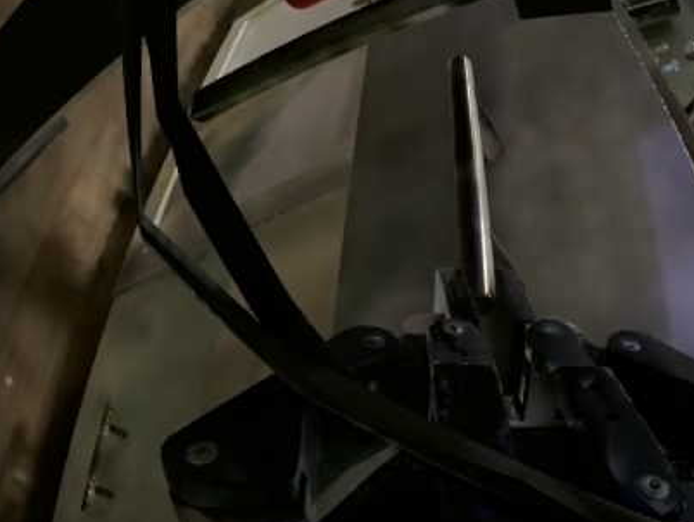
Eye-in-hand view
Q: How far away does pixel (42,165) sit from the point where this was shot (centimeters)? Digits only.
A: 91
Q: Is the separation between pixel (553,4) and the camera under 30 centimeters? Answer yes or no.
A: Yes.
Q: Estimate the real-world distance between pixel (102,353) and pixel (138,358). Give it in centimeters. Digits only.
A: 11
Q: Check which of pixel (575,431) and pixel (138,358) is farther from the camera.
A: pixel (138,358)
Q: Pick the nearer of pixel (328,89) and pixel (416,78).
A: pixel (416,78)
Q: Between pixel (575,431) and pixel (416,78), how far is it (centimeters)? Digits only.
A: 26
Q: What is the direct line distance between pixel (553,4) and pixel (42,165) (centimeters)? Digits only.
A: 97
Q: What's the range from the camera to pixel (102,353) (centimeters)? Digits only.
A: 76
